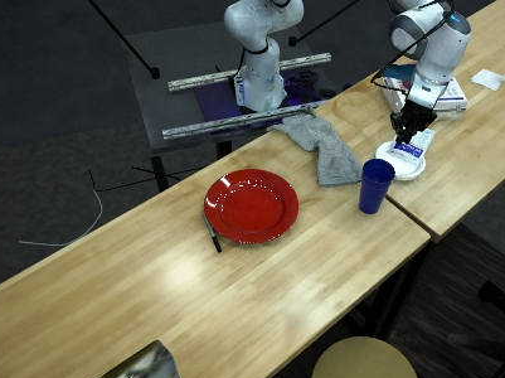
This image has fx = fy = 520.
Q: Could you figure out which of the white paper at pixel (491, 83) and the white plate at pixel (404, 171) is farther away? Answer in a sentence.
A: Out of the white paper at pixel (491, 83) and the white plate at pixel (404, 171), the one further from the camera is the white paper.
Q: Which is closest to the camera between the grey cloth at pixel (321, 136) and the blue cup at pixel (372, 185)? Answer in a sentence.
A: Of the grey cloth at pixel (321, 136) and the blue cup at pixel (372, 185), the one in front from the camera's view is the blue cup.
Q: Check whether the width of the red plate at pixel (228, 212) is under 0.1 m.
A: No.
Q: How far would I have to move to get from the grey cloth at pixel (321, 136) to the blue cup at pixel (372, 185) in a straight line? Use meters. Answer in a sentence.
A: The distance of the grey cloth at pixel (321, 136) from the blue cup at pixel (372, 185) is about 0.33 m.
